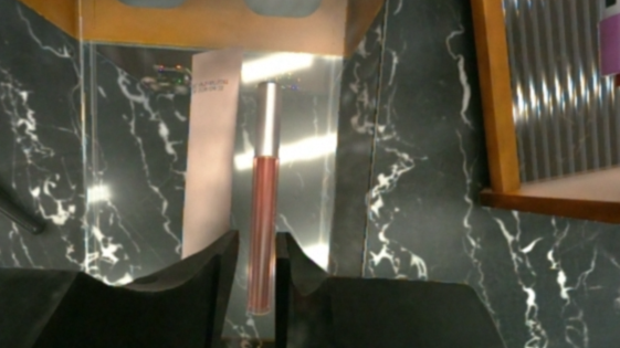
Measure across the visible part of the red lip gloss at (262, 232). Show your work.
Actual span ≈ 9.2 cm
Edges: (258, 314), (266, 155)
Apparent span = √((266 - 258)² + (314 - 155)²) = 159 px
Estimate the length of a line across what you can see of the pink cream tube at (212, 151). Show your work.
Actual span ≈ 2.6 cm
Edges: (187, 150), (234, 153)
Apparent span = √((234 - 187)² + (153 - 150)²) = 47 px
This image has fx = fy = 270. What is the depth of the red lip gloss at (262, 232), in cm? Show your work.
Distance from the camera = focal length · actual span / apparent span = 270 · 9.2 / 159 = 15.6 cm
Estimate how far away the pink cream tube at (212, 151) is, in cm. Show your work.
Distance from the camera = focal length · actual span / apparent span = 270 · 2.6 / 47 = 14.9 cm
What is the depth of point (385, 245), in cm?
25.2
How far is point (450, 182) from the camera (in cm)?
24.7
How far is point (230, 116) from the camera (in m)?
0.140
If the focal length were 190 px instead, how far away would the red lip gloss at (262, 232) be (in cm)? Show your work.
Distance from the camera = focal length · actual span / apparent span = 190 · 9.2 / 159 = 11.0 cm
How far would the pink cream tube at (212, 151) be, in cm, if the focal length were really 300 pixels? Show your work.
Distance from the camera = focal length · actual span / apparent span = 300 · 2.6 / 47 = 16.6 cm
